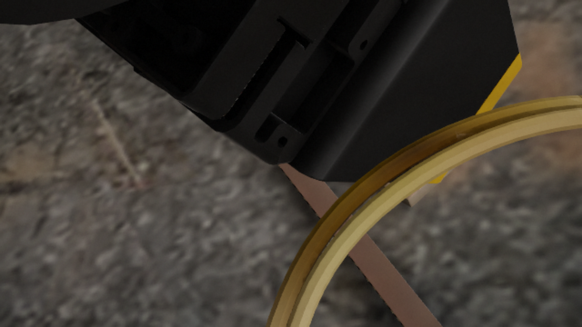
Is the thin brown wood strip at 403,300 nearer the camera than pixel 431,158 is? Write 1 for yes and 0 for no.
0

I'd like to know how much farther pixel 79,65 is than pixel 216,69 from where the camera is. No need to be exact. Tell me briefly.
Looks like 0.21 meters.

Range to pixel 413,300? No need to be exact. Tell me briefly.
It's about 0.29 meters away.

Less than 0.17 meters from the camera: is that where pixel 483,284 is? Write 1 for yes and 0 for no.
0

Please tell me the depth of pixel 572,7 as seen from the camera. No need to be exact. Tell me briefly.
0.34 meters from the camera.

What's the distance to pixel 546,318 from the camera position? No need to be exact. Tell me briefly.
Around 0.28 meters.

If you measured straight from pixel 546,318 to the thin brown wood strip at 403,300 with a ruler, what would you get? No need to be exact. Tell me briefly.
roughly 0.04 meters

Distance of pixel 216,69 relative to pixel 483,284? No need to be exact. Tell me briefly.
0.12 meters

